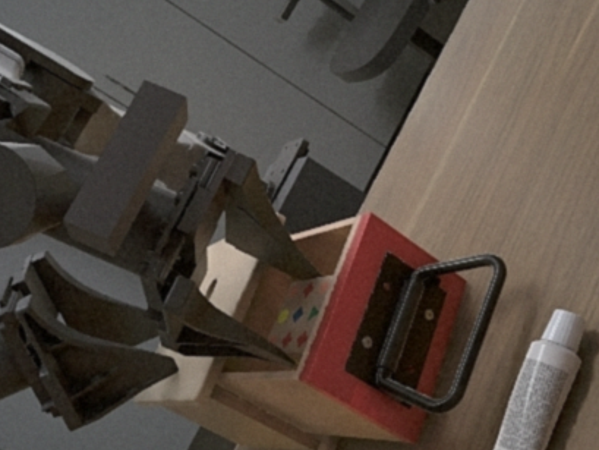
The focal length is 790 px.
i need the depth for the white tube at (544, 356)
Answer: ~15.5 in
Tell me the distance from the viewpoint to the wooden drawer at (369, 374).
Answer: ~18.4 in
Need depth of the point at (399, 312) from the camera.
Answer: ~19.0 in
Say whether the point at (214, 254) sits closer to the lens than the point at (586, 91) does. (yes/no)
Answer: No
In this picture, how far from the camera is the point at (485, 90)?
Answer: ~25.8 in
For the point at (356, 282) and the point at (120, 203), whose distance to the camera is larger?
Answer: The point at (356, 282)
